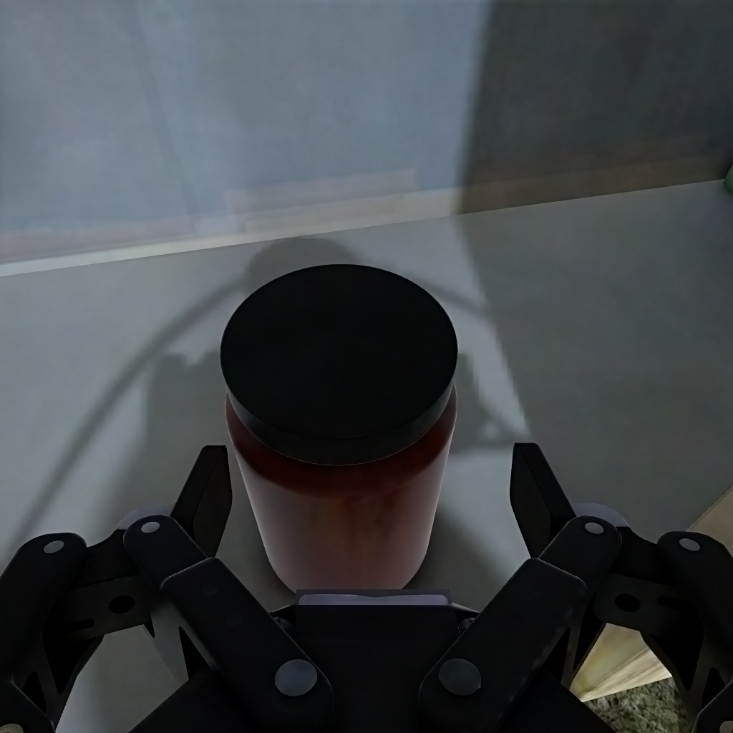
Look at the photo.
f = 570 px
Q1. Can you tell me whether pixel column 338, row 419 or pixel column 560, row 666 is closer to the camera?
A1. Should be pixel column 560, row 666.

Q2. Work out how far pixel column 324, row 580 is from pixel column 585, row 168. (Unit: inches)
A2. I'd say 13.4 inches.

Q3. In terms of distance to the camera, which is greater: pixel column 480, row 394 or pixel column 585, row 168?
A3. That would be pixel column 585, row 168.

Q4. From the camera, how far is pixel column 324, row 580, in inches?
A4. The depth is 8.0 inches.

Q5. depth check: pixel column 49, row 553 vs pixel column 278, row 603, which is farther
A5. My answer is pixel column 278, row 603.

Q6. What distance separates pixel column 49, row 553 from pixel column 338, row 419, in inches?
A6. My estimate is 2.7 inches.

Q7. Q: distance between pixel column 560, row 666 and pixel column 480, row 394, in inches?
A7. 7.7 inches

